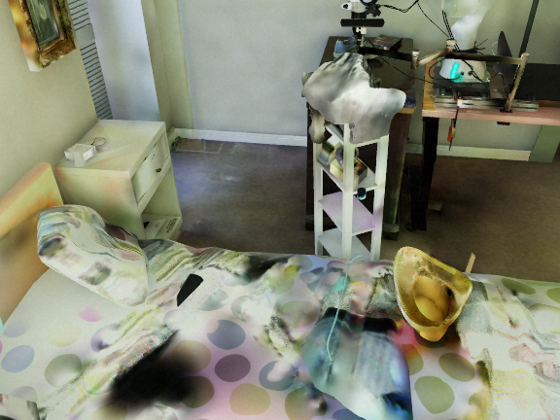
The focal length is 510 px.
From the viewpoint of this photo, the surface at (190, 91) is 3.49 metres away.
From the viewpoint of this photo, the small white box at (87, 154) is 2.18 metres away.
From the viewpoint of this photo, the surface at (558, 285) is 2.00 metres away.
From the viewpoint of this photo, the draped cloth at (360, 101) is 1.81 metres away.
From the viewpoint of this photo, the surface at (430, 13) is 2.94 metres away.
From the viewpoint of this photo, the hat at (438, 294) is 1.82 metres away.
The distance between the lens and the surface at (539, 265) is 2.58 metres.
In the real scene, the surface at (430, 13) and the hat at (438, 294) are separated by 1.82 metres, point to point.
